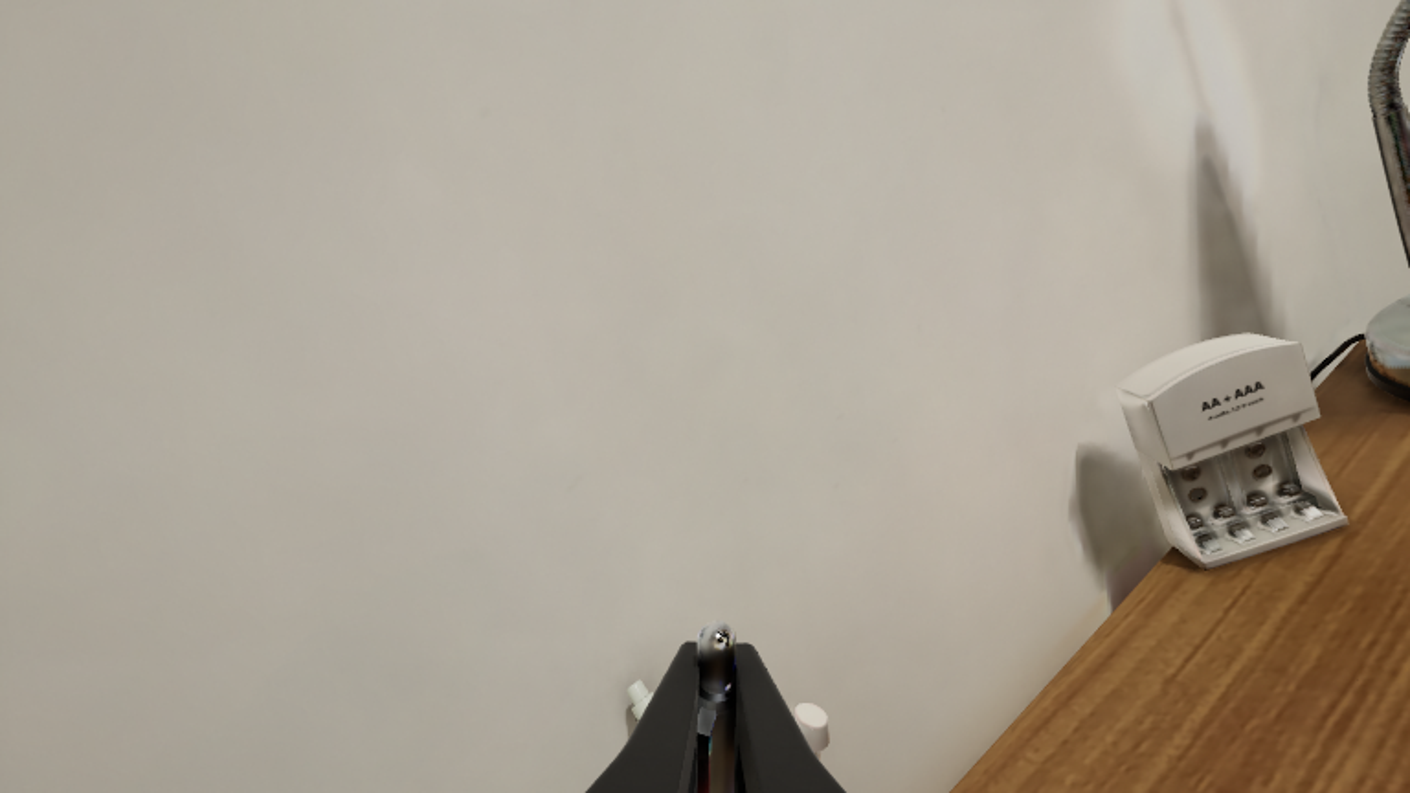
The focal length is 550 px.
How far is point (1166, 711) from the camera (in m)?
0.240
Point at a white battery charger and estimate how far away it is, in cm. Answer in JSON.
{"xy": [1245, 428], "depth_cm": 26.6}
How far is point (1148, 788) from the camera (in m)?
0.219
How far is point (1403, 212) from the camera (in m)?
0.322
